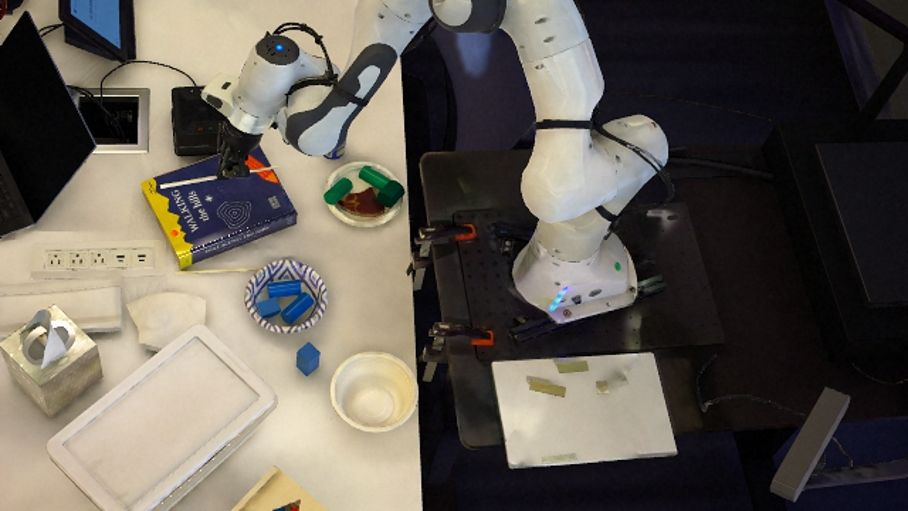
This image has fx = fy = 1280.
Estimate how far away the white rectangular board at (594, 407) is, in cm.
224.6
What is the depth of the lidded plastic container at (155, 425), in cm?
208.3
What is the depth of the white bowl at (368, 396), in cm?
224.0
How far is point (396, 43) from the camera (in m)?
2.04
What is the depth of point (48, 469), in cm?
215.2
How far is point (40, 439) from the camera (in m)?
2.18
